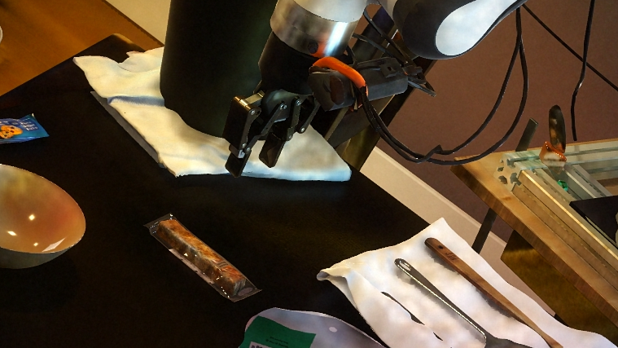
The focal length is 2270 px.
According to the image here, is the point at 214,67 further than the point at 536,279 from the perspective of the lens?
No

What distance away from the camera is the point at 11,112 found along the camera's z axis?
274.3cm

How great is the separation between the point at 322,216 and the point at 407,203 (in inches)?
62.54

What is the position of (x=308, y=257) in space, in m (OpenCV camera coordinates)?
(-0.001, 0.099, 2.697)

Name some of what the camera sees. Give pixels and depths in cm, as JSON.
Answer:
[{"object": "blue snack bar", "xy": [4, 128], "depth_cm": 267.6}, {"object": "wooden spoon", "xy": [469, 272], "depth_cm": 273.7}, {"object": "metal slotted spatula", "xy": [510, 345], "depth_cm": 264.2}, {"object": "small brown wrapped snack", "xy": [216, 273], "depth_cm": 256.7}, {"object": "towel", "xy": [116, 86], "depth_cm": 283.7}]

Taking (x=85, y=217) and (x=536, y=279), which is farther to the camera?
(x=536, y=279)

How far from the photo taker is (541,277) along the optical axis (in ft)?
9.700

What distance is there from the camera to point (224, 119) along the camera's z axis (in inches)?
109.94

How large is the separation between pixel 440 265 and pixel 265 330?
56.0cm

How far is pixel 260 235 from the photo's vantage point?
2.701 meters

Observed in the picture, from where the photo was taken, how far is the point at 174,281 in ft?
8.385

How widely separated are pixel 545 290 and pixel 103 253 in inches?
26.49

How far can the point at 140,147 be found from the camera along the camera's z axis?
2.779 meters

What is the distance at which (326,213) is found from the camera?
9.184 feet

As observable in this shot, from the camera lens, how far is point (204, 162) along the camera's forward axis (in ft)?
9.020

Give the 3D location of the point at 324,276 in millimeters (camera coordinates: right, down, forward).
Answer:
(18, 120, 2653)

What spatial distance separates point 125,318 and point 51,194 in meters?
0.171

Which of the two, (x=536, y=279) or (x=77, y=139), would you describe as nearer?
(x=77, y=139)
